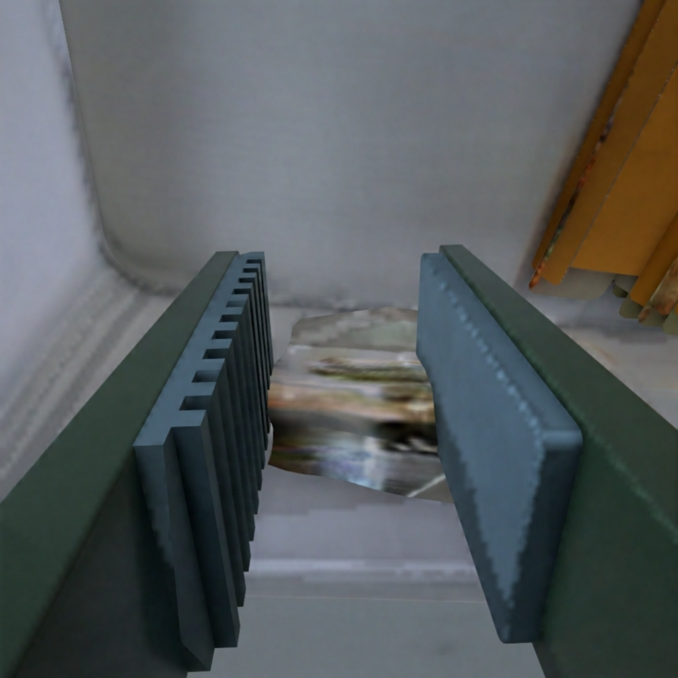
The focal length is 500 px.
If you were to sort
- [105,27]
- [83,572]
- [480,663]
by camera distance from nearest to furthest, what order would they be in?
[83,572] → [105,27] → [480,663]

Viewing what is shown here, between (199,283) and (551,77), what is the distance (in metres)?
0.114

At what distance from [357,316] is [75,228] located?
9.2 cm

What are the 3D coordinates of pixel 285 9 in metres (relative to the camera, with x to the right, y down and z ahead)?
(-0.012, -0.076, 0.117)

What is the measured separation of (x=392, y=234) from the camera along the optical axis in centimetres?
15.5

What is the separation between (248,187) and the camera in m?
0.144

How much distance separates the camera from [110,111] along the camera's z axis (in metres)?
0.130

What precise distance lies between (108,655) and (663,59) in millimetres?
146

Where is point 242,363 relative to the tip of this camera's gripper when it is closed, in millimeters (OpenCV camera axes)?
(-10, 5, -27)

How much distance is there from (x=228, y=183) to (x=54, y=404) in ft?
0.245

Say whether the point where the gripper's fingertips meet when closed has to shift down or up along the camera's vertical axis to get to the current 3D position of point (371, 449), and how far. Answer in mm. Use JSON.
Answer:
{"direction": "down", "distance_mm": 18}

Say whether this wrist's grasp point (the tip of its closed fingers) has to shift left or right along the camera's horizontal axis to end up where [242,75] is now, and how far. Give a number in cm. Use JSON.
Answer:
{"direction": "left", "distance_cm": 2.4}

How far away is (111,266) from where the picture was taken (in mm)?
158

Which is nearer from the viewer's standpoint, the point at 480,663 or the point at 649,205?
the point at 649,205

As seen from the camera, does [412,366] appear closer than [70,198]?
Yes

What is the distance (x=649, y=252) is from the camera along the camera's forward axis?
0.472 feet

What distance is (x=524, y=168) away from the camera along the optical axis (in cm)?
14.3

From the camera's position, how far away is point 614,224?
0.138m

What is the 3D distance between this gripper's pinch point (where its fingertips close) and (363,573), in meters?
0.062

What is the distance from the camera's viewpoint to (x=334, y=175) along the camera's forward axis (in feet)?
0.468

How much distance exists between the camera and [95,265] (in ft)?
0.501

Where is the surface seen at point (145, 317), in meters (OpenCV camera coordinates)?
(-0.060, -0.007, 0.157)

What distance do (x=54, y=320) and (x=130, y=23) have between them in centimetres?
7.6

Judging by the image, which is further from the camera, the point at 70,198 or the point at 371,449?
the point at 70,198

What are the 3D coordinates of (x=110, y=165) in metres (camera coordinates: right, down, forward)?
(-0.063, -0.048, 0.139)

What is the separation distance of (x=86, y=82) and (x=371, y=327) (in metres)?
0.098

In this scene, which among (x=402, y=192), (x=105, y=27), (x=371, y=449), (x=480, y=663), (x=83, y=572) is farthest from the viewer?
(x=480, y=663)
